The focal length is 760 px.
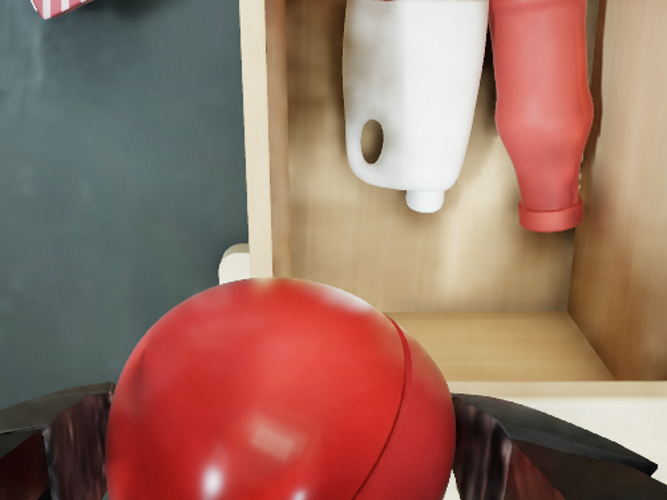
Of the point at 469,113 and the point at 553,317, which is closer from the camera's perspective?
the point at 469,113

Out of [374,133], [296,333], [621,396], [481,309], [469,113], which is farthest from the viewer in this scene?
[481,309]

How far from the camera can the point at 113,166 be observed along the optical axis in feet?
0.890

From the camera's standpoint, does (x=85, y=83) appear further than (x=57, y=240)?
No

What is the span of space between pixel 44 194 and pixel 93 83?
1.82 inches

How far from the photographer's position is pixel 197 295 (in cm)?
12.2

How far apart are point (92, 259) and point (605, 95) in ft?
0.619

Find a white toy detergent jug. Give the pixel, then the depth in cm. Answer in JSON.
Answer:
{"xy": [415, 71], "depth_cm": 21.8}

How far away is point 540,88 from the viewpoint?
22.0cm

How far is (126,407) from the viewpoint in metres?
0.112

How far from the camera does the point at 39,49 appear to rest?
0.257 metres

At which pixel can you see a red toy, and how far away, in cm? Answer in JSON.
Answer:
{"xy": [549, 64], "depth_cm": 21.7}

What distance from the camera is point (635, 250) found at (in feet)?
0.699

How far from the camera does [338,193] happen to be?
0.259 m

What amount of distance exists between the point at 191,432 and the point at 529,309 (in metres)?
0.193

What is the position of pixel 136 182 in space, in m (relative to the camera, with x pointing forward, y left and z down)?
(0.273, 0.072, -0.024)

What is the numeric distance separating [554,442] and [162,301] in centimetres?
21.2

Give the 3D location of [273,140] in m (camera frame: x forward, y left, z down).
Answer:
(0.183, 0.015, -0.027)

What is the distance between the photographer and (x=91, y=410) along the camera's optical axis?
12.2 centimetres
